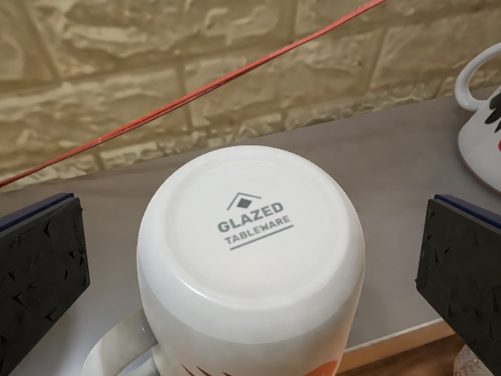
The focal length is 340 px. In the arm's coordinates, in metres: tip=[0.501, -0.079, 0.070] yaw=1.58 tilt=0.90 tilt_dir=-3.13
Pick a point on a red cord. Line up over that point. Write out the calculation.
Red cord: pixel (115, 134)
Going straight down, the gripper lands at: (249, 331)
Error right in the picture ~ -0.073 m
Error up in the picture ~ 0.093 m
Picture right, in the arm's axes = (cos(yaw), sin(yaw)) = (cos(1.58), sin(1.58)) = (-0.009, 1.000)
Picture up, in the arm's axes = (-sin(yaw), cos(yaw)) = (-1.000, -0.009)
Move = error right * picture right + error up * picture up = -0.073 * (-0.009, 1.000) + 0.093 * (-1.000, -0.009) = (-0.092, -0.074) m
New position = tip + move = (0.501, -0.079) + (-0.092, -0.074) = (0.409, -0.153) m
Distance to move = sqrt((-0.092)**2 + (-0.074)**2) = 0.118 m
Lined up to begin with (within 0.02 m)? 0.118 >= 0.02, so no
